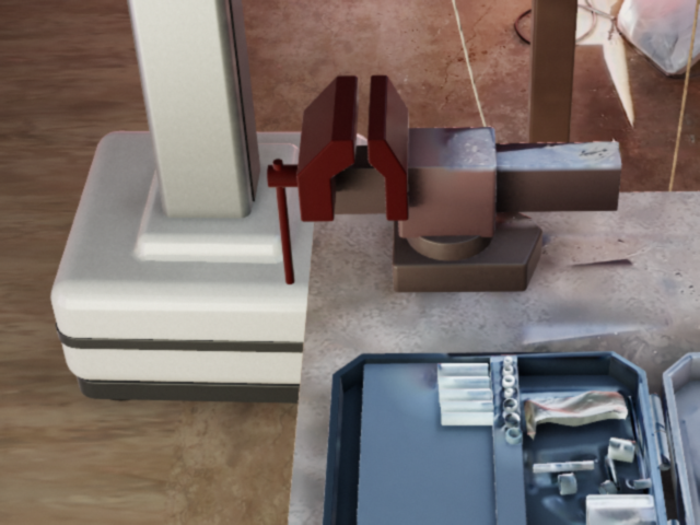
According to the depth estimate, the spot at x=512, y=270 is 2.08 m from the camera.
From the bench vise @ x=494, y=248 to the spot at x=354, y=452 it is 0.39 m.
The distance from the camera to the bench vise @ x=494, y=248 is 2.10 m.
